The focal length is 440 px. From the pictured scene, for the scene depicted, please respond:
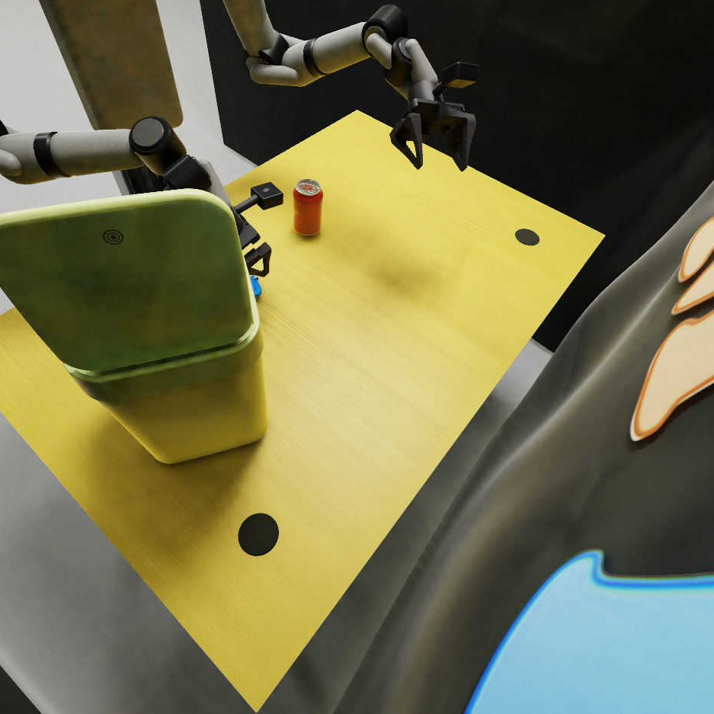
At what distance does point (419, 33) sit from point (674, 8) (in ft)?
2.187

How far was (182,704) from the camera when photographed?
1115mm

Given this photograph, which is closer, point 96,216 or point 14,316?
point 96,216

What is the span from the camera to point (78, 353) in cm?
42.2

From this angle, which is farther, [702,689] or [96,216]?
[96,216]

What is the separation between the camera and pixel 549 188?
4.596ft

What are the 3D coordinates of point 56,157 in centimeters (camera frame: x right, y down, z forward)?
(-43.7, -29.1, 61.4)

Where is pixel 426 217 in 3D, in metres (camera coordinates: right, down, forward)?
(0.170, -0.343, 1.068)

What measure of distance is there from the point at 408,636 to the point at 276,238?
0.800 m

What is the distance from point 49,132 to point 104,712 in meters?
1.311

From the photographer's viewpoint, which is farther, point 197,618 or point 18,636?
point 18,636

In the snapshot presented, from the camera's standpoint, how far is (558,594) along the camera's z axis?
301mm

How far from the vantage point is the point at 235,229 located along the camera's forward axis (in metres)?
0.372

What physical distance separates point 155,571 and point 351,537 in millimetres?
278

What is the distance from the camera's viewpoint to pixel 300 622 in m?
0.594

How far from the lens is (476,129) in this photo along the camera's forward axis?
141.7 cm

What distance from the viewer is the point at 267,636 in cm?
58.2
